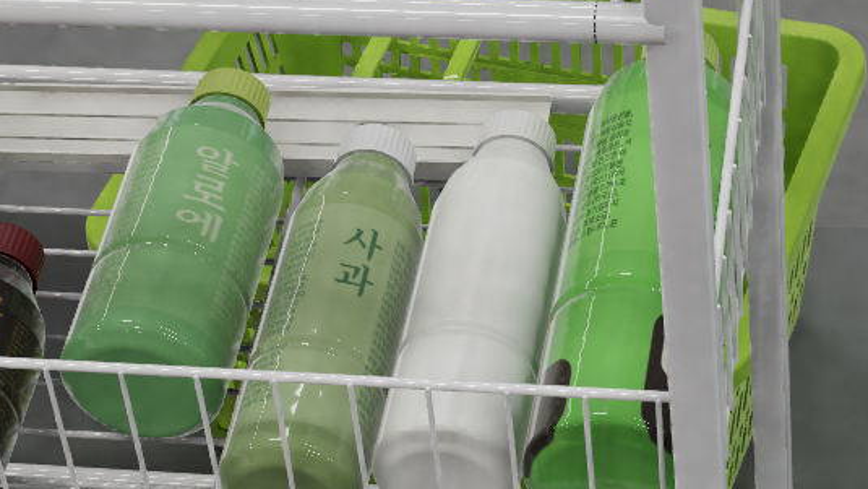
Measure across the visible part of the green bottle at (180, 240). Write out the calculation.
True size ≈ 6.2 cm
Edge pixels: (108, 216), (262, 267)
Size in the image = √((262 − 108)² + (267 − 216)²) = 162 px
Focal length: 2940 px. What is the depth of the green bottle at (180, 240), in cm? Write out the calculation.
Depth = focal length × true size ÷ size in the image = 2940 × 6.2 ÷ 162 = 112.5 cm
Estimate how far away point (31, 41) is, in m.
1.86
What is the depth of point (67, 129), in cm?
122.1
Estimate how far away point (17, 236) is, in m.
1.13
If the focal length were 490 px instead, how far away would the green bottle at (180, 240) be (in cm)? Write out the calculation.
Depth = focal length × true size ÷ size in the image = 490 × 6.2 ÷ 162 = 18.8 cm
